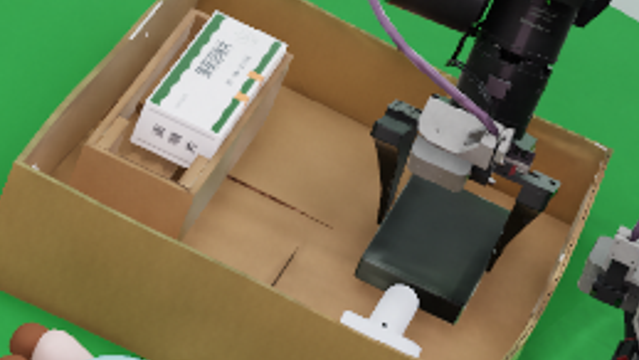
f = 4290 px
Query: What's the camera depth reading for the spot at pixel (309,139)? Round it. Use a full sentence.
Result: The range from the camera to the spot at pixel (309,139) is 3.1 m.
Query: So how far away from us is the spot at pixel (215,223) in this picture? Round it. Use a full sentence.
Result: The camera is separated from the spot at pixel (215,223) by 3.0 m.
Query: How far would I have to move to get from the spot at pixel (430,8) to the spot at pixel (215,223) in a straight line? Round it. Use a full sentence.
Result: The straight-line distance between the spot at pixel (430,8) and the spot at pixel (215,223) is 0.2 m.
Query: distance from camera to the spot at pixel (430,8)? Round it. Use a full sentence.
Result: Looking through the camera, the spot at pixel (430,8) is about 2.9 m away.
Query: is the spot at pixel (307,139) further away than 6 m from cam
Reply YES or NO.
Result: NO
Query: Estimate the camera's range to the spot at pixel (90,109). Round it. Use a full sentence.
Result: The spot at pixel (90,109) lies at roughly 3.0 m from the camera.
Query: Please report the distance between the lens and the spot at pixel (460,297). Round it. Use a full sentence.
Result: Along the camera's viewing axis, the spot at pixel (460,297) is 2.9 m out.
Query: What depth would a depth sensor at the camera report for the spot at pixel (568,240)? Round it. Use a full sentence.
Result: In camera coordinates, the spot at pixel (568,240) has a depth of 3.0 m.
